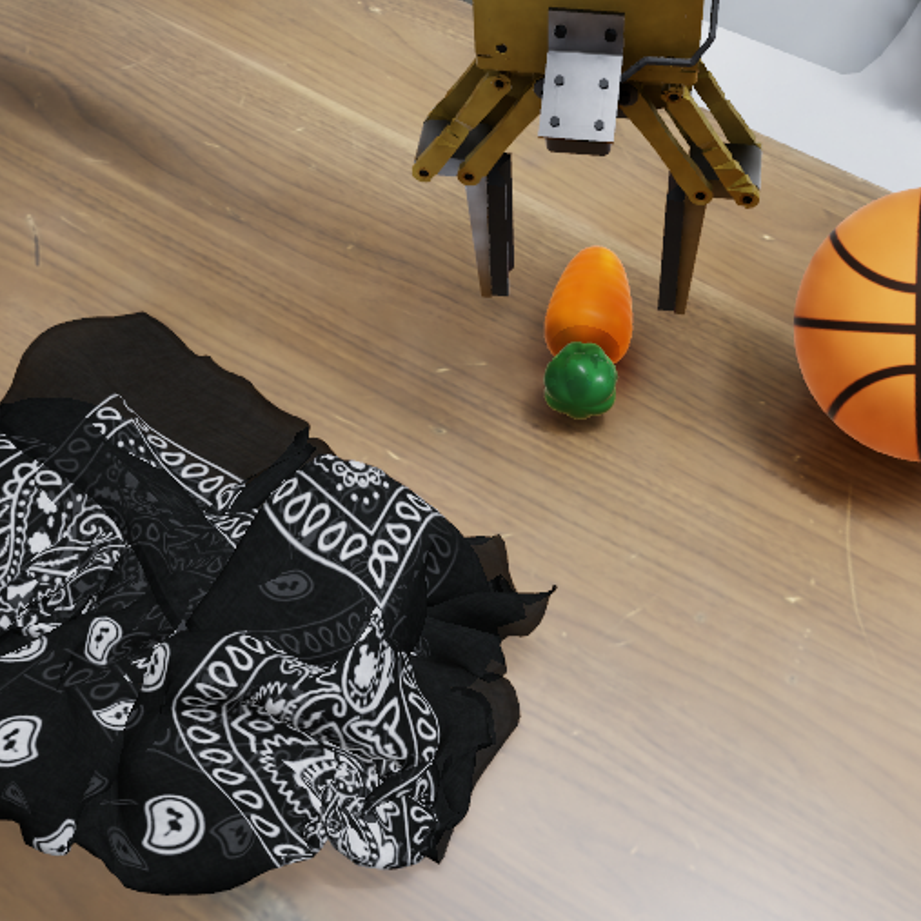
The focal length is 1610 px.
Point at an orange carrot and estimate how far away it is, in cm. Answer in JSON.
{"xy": [593, 333], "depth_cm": 71.9}
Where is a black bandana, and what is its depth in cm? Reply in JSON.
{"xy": [155, 663], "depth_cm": 58.7}
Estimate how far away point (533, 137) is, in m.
0.849
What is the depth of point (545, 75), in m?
0.582
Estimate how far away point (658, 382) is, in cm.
74.4
